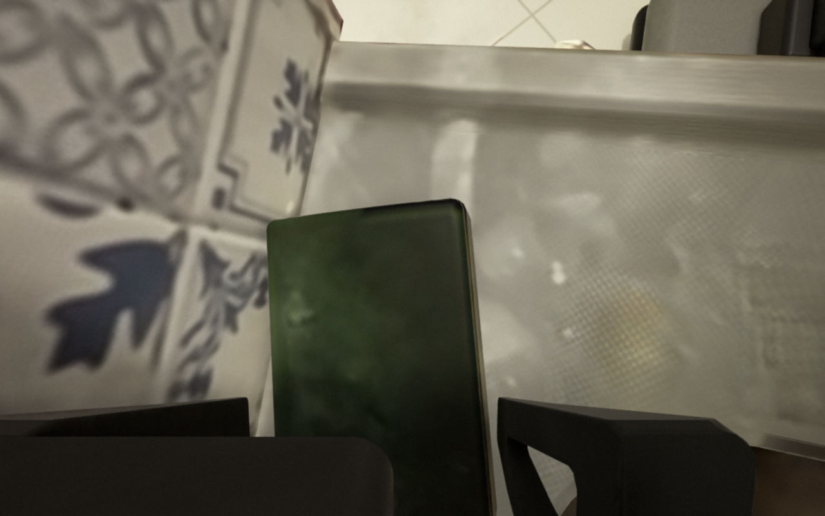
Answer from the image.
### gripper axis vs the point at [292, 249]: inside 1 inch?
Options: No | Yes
No

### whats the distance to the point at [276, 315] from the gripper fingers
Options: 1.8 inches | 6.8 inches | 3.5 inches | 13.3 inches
1.8 inches

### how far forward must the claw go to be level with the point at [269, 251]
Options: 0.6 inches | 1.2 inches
0.6 inches

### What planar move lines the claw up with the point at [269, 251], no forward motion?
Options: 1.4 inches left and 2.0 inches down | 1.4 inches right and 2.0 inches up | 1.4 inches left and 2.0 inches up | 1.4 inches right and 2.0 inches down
1.4 inches left and 2.0 inches up

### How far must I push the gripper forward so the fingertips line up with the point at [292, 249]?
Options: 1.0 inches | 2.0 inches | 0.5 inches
0.5 inches

